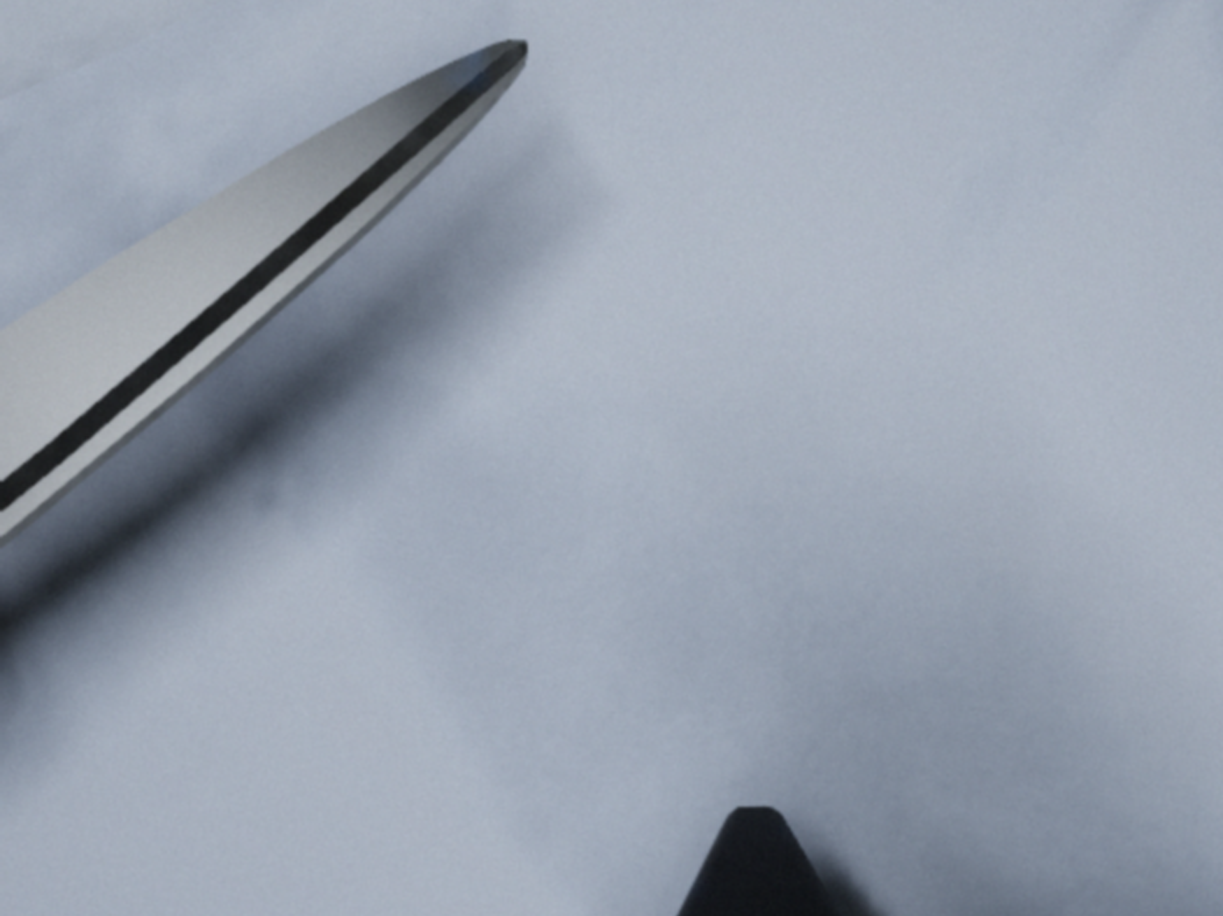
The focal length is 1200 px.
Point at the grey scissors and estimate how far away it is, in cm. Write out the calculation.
Location: (129, 368)
Opposite edges: (192, 209), (278, 312)
Apparent span = √((278 − 192)² + (312 − 209)²) = 134 px
Real span ≈ 1.4 cm
Distance from the camera = focal length × real span ÷ apparent span = 1200 × 1.4 ÷ 134 = 12.5 cm
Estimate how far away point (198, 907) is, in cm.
12.8
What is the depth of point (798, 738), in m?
0.135
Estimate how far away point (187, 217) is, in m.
0.124
